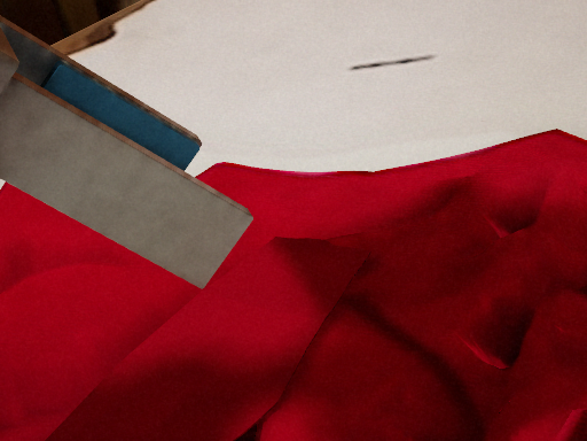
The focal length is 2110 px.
1. Tell me the distance from the camera to the spot at (479, 157). I need it in centimetres.
74.0
2. Tell me the distance from the camera to the spot at (281, 207). I need it in centimetres.
72.1
3. Tell me the distance from the camera to the spot at (24, 237). I need it in centimetres.
71.7
4. Tell me the distance from the camera to the spot at (577, 219). I need it in centimetres.
63.4
5. Tell me the distance from the camera to the spot at (173, 133). I need it in centimetres.
56.2
6. Tell me the distance from the camera to the spot at (420, 192). I need it in centimetres.
71.5
7. How far back from the lens is the spot at (344, 278) in centimetres?
64.3
8. What's the straight distance from the spot at (281, 207) over to the spot at (420, 192) in centimetres?
4.8
